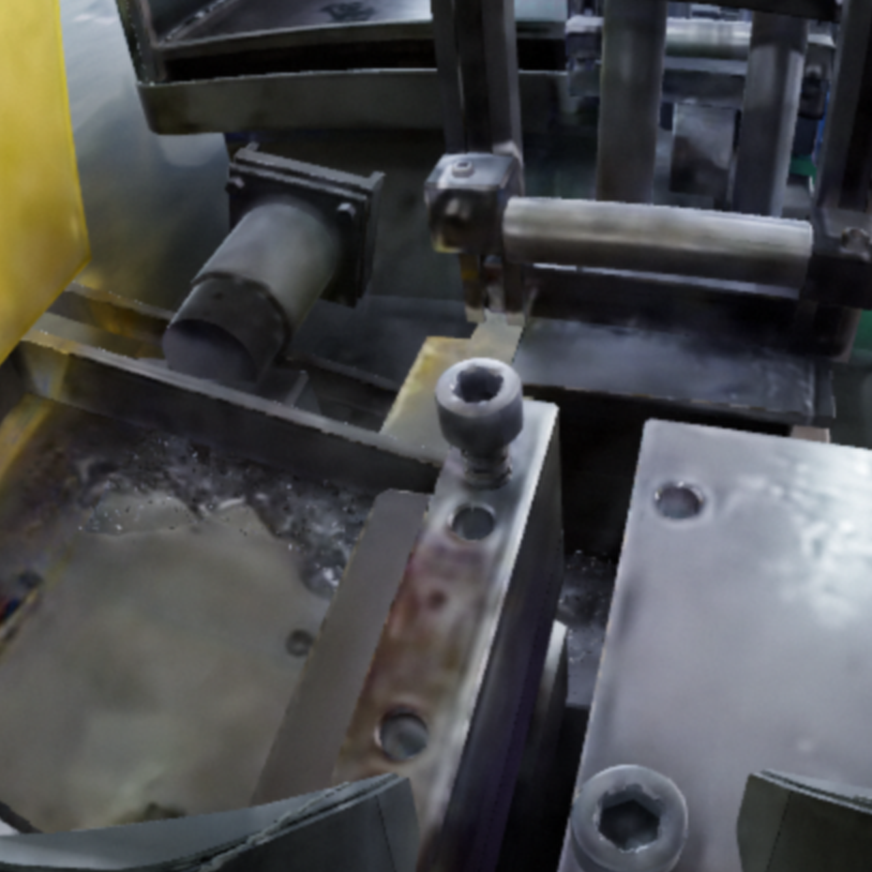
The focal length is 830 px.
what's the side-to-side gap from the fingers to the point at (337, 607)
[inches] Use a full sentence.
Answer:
Relative to the jaws, the side-to-side position of the point at (337, 607) is 2.1 inches to the left.
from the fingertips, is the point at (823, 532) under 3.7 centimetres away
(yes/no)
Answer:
No
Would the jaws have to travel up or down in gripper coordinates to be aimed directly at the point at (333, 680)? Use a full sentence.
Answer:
To aim directly at the point at (333, 680), the end effector must shift, in its own frame, down.
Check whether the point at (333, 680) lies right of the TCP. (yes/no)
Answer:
No
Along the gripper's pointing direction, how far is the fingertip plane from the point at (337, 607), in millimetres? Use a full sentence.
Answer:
The forward distance from the fingertips along the gripper's pointing direction to the point at (337, 607) is 84 millimetres.
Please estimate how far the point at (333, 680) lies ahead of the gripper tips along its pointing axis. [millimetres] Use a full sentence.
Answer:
The point at (333, 680) lies ahead of the gripper tips, along the gripper axis, by 66 millimetres.
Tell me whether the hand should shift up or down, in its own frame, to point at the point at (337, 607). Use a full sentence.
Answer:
For pointing at the point at (337, 607), the required vertical shift in the gripper's frame is down.
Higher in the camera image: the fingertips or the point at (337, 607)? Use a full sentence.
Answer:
In the camera image, the point at (337, 607) appears higher than the fingertips.
